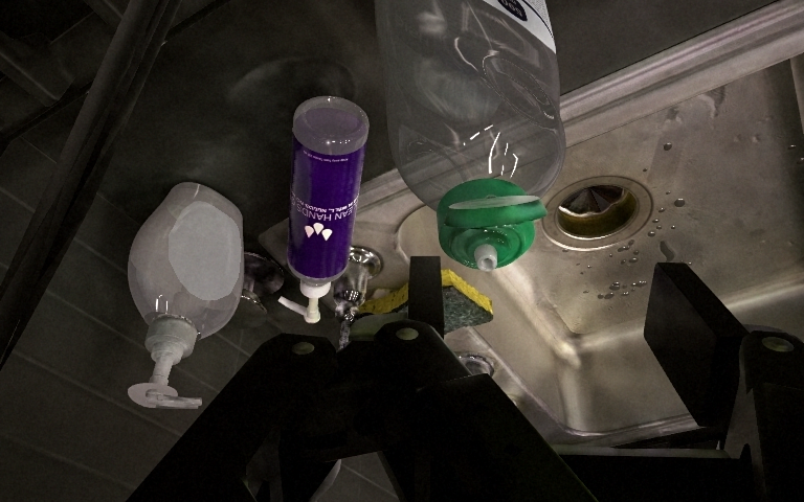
**Question:** For the hand to aim right at the clear dish soap bottle at [472, 131], up or down according to its camera?
**Answer:** Up.

**Question:** What about the purple bottle at [339, 155], within 10 cm of the jaw tips? True or false?
**Answer:** False.

**Question:** how far forward along the gripper's pointing direction is the spot at [179, 98] relative to the finger tips
**Answer:** 28.1 cm.

